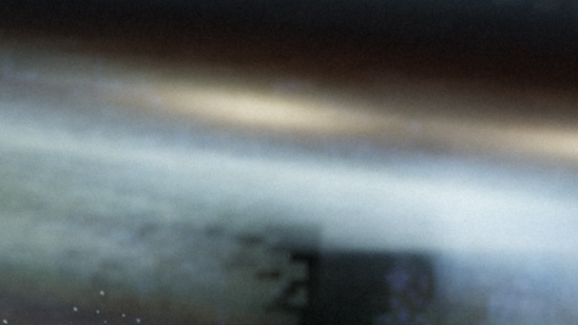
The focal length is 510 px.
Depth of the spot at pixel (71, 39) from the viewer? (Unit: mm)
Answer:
88 millimetres, roughly.
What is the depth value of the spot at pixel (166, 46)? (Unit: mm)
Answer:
Around 87 millimetres.
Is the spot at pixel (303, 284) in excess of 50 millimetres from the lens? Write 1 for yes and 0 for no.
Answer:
1
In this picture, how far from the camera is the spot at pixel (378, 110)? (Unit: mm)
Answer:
The camera is 82 millimetres from the spot at pixel (378, 110).
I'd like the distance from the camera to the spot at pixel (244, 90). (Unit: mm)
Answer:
Somewhere near 84 millimetres.
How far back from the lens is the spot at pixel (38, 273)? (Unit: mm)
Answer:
Its depth is about 97 millimetres.
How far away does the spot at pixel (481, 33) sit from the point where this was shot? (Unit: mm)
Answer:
Its depth is about 87 millimetres.
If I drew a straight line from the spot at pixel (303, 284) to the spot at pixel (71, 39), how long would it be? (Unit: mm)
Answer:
58 millimetres
